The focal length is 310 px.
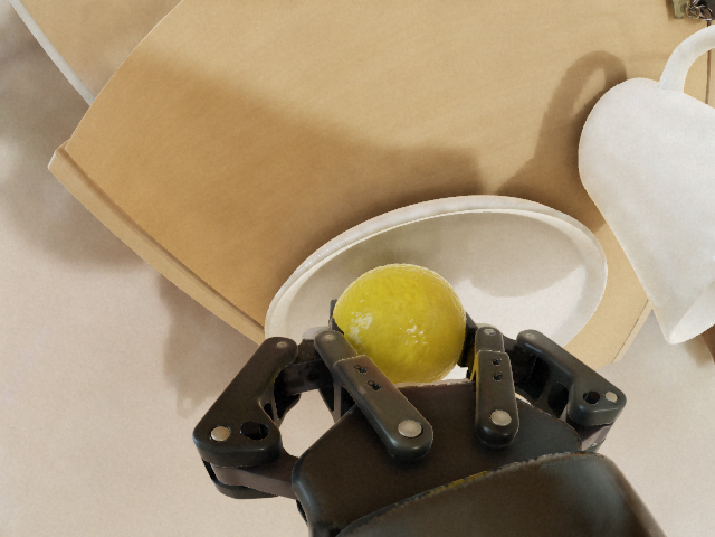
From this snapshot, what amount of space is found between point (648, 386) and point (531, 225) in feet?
1.62

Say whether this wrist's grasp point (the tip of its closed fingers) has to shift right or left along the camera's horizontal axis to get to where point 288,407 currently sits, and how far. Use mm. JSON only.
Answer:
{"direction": "left", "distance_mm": 47}

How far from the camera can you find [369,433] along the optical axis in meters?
0.07

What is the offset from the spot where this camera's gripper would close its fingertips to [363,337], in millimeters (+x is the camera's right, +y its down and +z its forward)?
(-18, 3, -50)

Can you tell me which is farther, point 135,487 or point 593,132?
point 135,487

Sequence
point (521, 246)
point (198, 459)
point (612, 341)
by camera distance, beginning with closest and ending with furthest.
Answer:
point (521, 246), point (198, 459), point (612, 341)

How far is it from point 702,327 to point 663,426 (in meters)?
0.45

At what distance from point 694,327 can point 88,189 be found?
1.052 feet

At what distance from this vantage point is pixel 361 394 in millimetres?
82

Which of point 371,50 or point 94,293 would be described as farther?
point 94,293

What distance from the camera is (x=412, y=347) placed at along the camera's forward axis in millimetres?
117

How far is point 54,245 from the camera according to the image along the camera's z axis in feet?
0.58

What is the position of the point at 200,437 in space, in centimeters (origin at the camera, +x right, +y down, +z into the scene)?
(-4.1, 4.4, 6.6)

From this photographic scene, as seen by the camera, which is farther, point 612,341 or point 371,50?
point 612,341

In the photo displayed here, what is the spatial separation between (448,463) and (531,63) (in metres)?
0.14

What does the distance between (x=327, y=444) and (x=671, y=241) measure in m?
0.12

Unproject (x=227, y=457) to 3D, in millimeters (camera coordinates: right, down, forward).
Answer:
(-33, 48, 65)

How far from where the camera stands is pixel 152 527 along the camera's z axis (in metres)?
0.16

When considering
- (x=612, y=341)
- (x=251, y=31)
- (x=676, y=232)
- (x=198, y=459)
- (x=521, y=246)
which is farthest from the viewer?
(x=612, y=341)

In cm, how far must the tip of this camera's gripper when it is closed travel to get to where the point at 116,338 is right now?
24.1

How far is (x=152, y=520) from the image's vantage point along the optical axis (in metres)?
0.16

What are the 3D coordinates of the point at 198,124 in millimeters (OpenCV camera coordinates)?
(-69, -63, 114)

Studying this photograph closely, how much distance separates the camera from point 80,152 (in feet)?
0.37

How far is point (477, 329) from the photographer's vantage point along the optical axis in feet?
0.42

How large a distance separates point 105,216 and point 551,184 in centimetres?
25.5

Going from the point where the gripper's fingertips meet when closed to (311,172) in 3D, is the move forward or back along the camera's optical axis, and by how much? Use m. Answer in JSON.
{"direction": "back", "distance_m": 0.034}

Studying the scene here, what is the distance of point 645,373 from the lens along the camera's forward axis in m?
0.35
